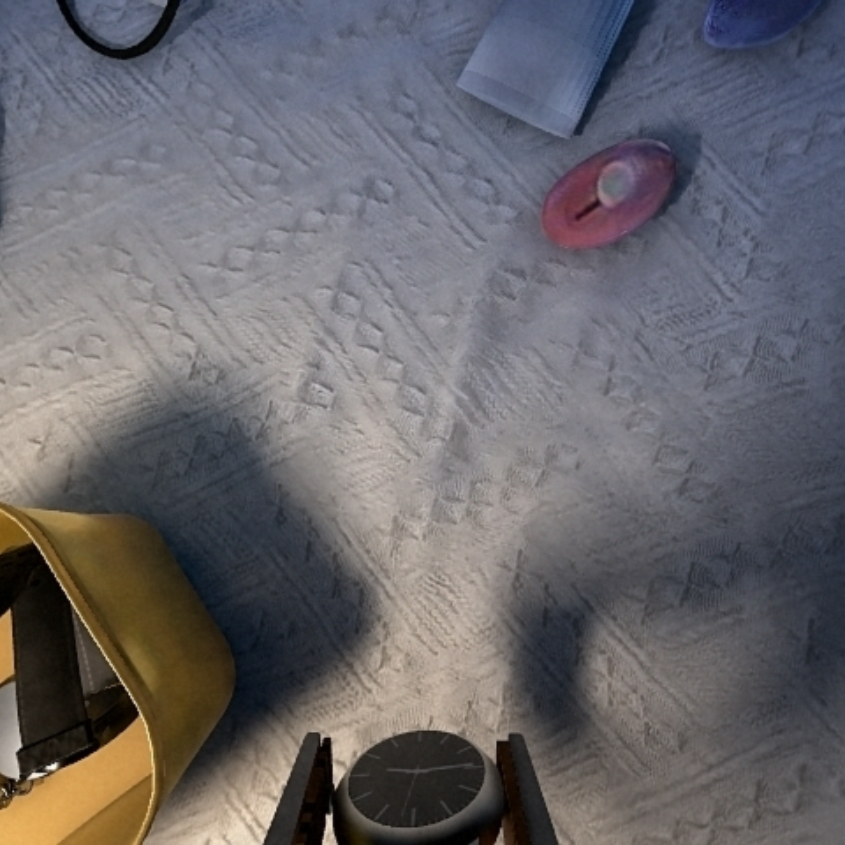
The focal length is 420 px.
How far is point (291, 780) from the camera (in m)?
0.10
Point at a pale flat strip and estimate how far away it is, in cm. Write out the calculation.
Pixel: (518, 53)
Endpoints: (491, 21), (601, 71)
Size in pixels = √((601 - 491)² + (71 - 21)²) = 121 px
True size ≈ 4.9 cm
Distance from the camera = focal length × true size / size in pixels = 420 × 4.9 / 121 = 17.0 cm
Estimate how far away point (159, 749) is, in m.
0.11
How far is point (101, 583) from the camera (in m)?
0.13
